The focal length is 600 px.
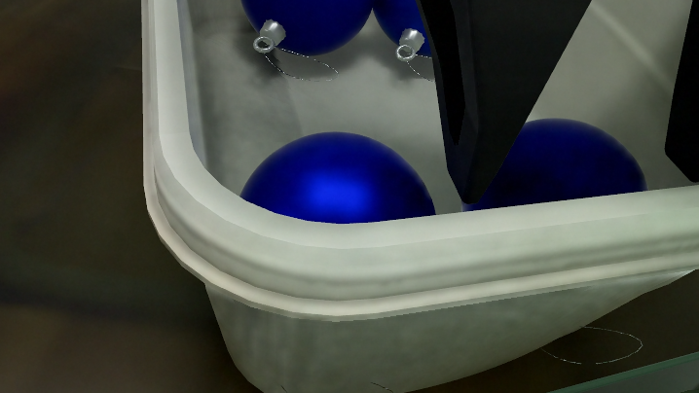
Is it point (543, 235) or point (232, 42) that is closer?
point (543, 235)

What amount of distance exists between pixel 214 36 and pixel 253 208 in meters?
0.19

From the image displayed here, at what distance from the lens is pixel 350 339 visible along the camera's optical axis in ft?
0.39

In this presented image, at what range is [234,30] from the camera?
268mm

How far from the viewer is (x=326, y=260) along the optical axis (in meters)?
0.09

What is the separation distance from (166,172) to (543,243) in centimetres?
6.2

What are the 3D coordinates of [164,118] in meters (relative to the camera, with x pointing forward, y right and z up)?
(0.106, -0.033, 0.014)

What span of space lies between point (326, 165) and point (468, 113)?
0.106 feet

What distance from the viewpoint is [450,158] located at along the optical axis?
150 mm

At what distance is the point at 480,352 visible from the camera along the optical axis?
0.14m

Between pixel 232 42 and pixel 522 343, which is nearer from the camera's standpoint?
pixel 522 343

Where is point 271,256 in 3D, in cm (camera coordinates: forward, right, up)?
(8.9, -1.2, -0.9)

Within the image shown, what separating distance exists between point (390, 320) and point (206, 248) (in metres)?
0.04

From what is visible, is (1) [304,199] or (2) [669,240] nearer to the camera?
(2) [669,240]

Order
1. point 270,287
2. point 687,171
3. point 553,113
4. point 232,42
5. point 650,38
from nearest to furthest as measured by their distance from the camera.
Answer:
point 270,287, point 687,171, point 650,38, point 553,113, point 232,42

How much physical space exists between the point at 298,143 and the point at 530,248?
0.06 metres

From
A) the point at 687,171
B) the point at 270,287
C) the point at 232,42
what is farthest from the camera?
the point at 232,42

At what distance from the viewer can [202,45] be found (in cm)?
25.5

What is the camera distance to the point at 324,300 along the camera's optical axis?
0.09 m

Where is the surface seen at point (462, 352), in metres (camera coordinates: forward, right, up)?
(0.136, 0.026, -0.035)

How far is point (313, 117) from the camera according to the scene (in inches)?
8.97

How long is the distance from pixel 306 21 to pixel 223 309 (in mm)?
135

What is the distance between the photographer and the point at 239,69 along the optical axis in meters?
0.25
